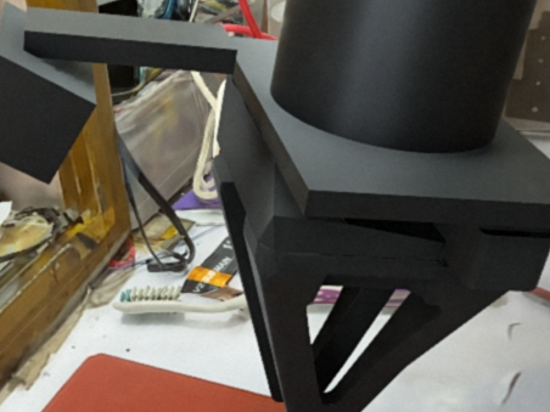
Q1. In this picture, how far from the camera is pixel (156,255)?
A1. about 46 cm

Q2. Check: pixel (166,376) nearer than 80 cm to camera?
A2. yep

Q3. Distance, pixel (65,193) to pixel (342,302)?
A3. about 23 cm

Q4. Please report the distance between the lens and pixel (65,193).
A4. about 45 cm

